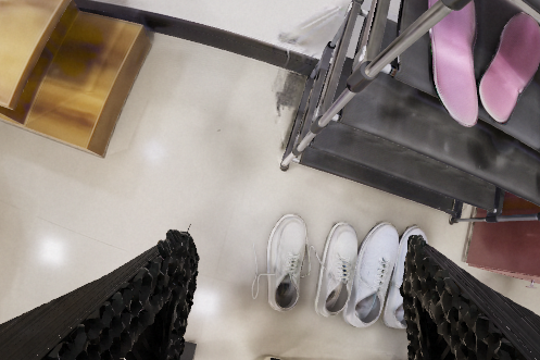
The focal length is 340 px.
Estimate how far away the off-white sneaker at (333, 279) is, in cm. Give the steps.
Actual size ≈ 22.8 cm
Endpoints: (333, 226), (333, 316)
Size in pixels = 316 - 226 = 90 px
Depth = focal length · actual size / size in pixels = 340 · 22.8 / 90 = 86.1 cm
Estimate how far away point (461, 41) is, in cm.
36.6
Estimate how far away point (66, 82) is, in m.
0.654
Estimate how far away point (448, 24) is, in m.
0.367
